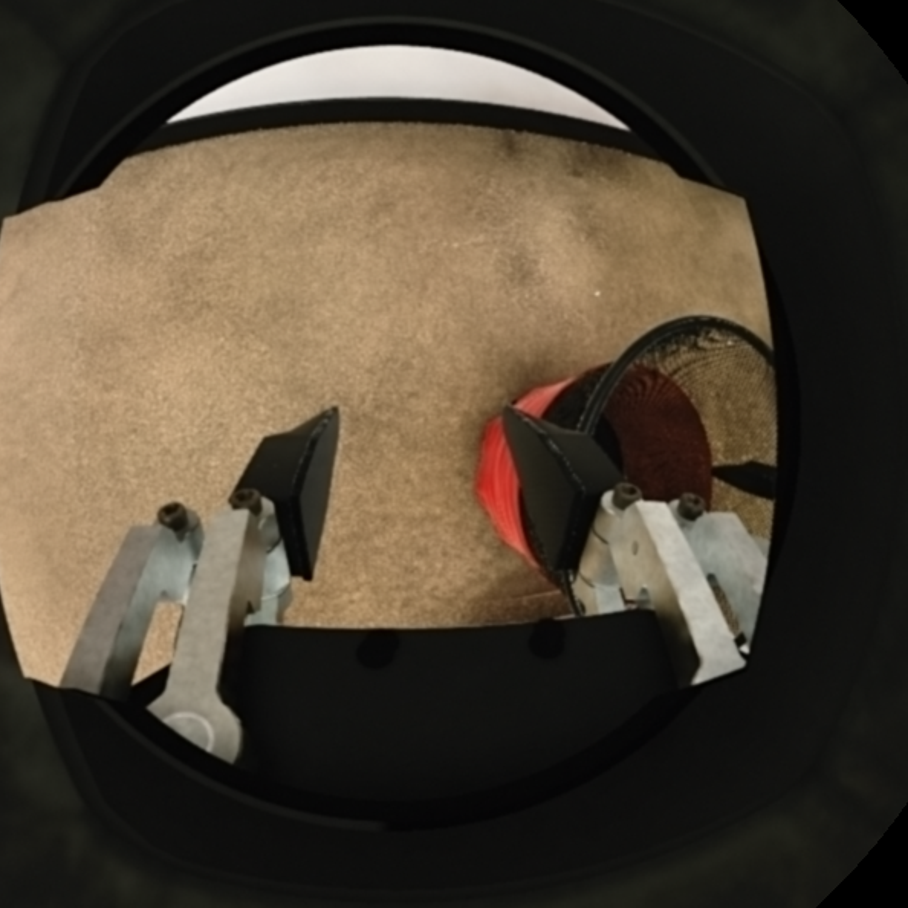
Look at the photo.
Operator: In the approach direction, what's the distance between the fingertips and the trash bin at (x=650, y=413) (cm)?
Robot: 23.7 centimetres
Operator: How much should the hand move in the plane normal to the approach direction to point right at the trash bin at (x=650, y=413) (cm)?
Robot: right by 25.3 centimetres, down by 9.7 centimetres
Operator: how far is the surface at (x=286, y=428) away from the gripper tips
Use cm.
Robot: 35.4 centimetres
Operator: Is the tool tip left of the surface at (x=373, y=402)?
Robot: no
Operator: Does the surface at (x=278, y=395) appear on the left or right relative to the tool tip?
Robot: left
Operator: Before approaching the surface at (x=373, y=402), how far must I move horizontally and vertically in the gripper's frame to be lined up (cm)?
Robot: left by 3.1 centimetres, down by 12.2 centimetres
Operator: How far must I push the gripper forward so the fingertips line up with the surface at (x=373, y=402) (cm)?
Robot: 31.4 centimetres
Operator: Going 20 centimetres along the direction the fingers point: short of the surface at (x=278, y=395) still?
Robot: yes
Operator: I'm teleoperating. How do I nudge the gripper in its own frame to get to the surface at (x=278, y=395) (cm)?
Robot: left by 13.5 centimetres, down by 11.2 centimetres, forward by 31.2 centimetres
